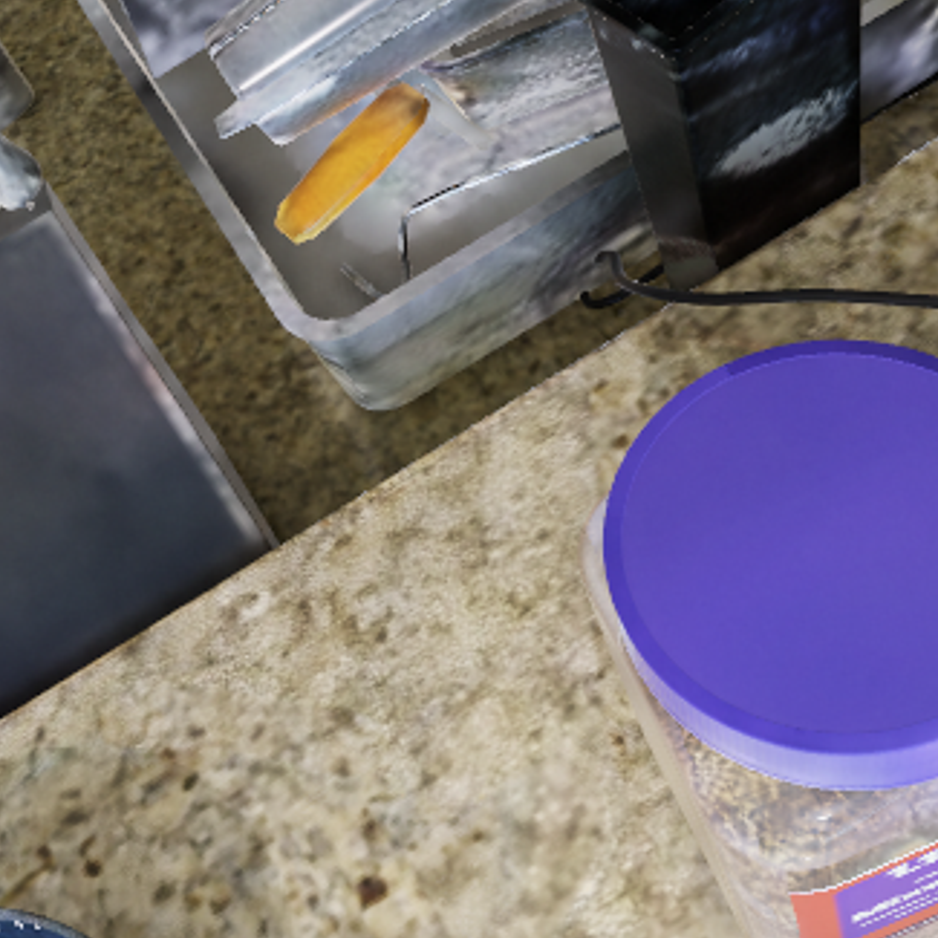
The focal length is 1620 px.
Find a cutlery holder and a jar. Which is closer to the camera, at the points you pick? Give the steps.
Cutlery holder: pixel (772, 114), depth ≈ 66.6 cm
Jar: pixel (875, 907), depth ≈ 44.0 cm
Comparison: 44.0 < 66.6
Closer: jar
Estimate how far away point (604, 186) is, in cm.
74.9
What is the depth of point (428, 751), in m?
0.584
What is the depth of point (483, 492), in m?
0.637
